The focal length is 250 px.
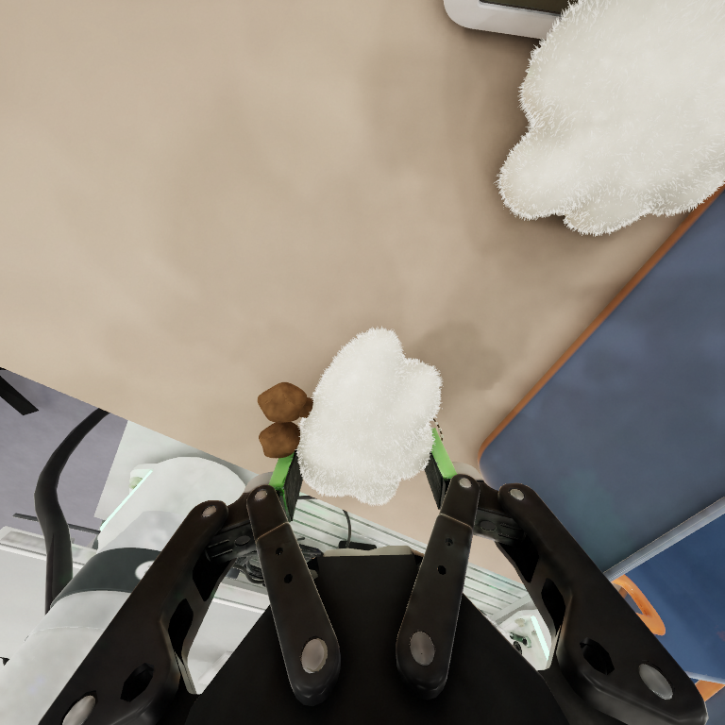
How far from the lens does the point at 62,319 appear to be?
14.8cm

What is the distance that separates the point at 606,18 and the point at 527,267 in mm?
86

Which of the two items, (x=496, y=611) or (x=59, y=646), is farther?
(x=496, y=611)

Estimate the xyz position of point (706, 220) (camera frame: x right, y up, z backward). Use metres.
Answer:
(0.170, 0.070, -0.123)

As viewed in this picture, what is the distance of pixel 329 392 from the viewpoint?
0.107 meters

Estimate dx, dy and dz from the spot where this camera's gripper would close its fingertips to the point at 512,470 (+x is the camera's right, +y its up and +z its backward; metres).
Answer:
(0.096, -0.022, -0.001)

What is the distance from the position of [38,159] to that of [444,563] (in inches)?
9.39

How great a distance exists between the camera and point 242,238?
132mm

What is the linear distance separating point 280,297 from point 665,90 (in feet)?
0.533

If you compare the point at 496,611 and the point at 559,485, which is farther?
the point at 496,611

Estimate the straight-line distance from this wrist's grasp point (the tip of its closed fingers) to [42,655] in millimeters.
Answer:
306

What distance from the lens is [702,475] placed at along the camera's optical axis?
0.090 meters

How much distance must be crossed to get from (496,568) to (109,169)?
43.8 cm

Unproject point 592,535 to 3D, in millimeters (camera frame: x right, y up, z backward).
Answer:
(102, -77, -110)

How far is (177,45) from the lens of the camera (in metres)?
0.103

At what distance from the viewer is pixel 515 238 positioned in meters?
0.135

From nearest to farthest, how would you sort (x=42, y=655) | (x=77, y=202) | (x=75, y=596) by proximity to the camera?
(x=77, y=202) < (x=42, y=655) < (x=75, y=596)

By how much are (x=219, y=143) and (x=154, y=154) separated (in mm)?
32

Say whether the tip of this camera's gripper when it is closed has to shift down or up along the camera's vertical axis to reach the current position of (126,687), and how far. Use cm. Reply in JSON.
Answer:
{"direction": "down", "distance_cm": 2.8}

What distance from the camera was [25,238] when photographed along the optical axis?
0.426ft

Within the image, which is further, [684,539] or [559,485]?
[684,539]

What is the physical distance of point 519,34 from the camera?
0.101 m

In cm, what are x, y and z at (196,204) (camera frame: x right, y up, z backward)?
(-8.4, 8.0, -12.6)

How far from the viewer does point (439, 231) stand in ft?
0.437

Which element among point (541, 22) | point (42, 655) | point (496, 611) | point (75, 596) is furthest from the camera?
point (496, 611)

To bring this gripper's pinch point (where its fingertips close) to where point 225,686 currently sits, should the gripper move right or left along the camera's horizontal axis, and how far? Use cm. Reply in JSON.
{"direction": "left", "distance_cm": 3.1}

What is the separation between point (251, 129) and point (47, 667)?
390 mm
